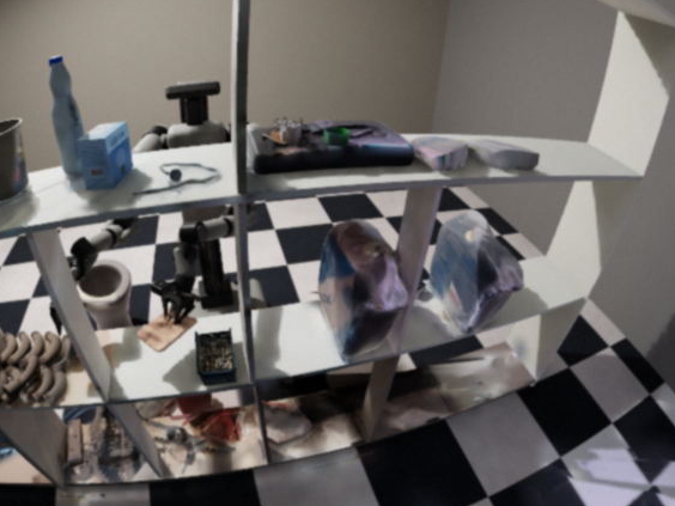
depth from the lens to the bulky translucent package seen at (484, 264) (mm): 1086
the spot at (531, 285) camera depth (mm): 1429
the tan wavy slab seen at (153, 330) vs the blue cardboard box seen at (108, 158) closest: blue cardboard box
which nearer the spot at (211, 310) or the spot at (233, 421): spot at (233, 421)
